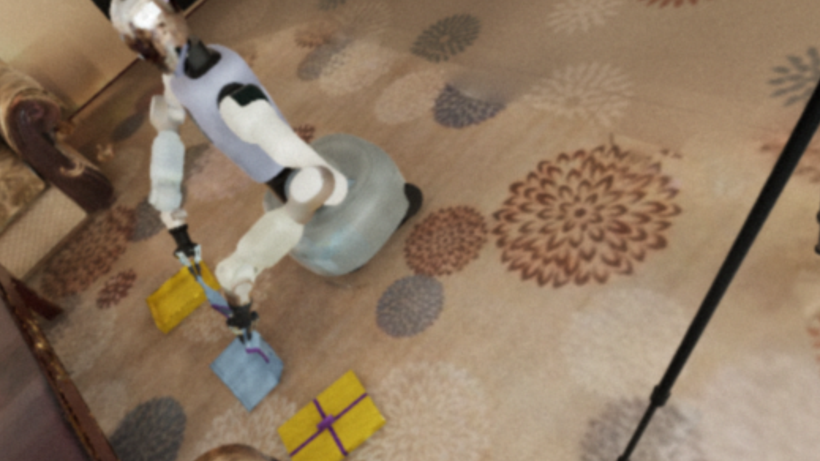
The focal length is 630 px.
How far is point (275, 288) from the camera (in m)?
2.406
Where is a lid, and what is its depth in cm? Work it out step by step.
Pixel: (316, 425)
Edge pixels: (290, 459), (369, 395)
Size in pixels = √((369 − 290)² + (459 − 395)²) = 102 px
Real size ≈ 30.4 cm
Depth = focal length × real size ÷ size in pixels = 630 × 30.4 ÷ 102 = 187.8 cm
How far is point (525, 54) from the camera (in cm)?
261.7
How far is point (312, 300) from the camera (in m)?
2.284
